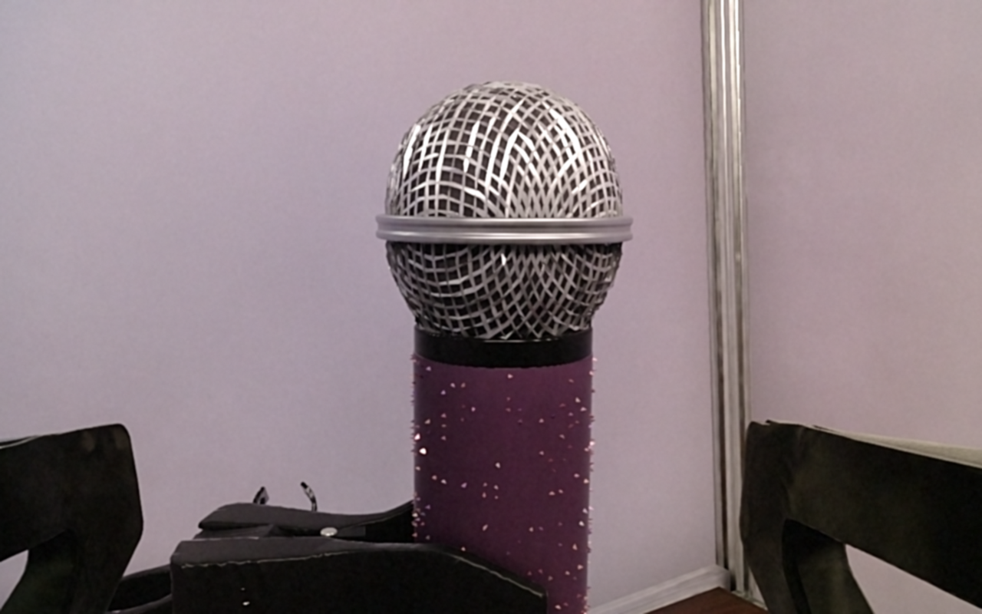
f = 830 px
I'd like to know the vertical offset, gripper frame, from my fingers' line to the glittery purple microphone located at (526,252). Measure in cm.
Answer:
up by 1.5
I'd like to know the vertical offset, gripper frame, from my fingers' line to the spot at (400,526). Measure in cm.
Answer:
down by 5.4
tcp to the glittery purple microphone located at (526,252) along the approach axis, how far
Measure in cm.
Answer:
5.1
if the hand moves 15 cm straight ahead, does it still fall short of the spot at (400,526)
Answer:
no
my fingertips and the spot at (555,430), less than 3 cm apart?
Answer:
no
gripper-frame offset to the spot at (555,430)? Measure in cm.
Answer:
right by 1.8, down by 2.0 and forward by 5.1
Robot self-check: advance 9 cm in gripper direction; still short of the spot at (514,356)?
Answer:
no
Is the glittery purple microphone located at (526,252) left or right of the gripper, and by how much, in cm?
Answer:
right by 1.2
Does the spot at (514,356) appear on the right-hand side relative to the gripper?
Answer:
yes
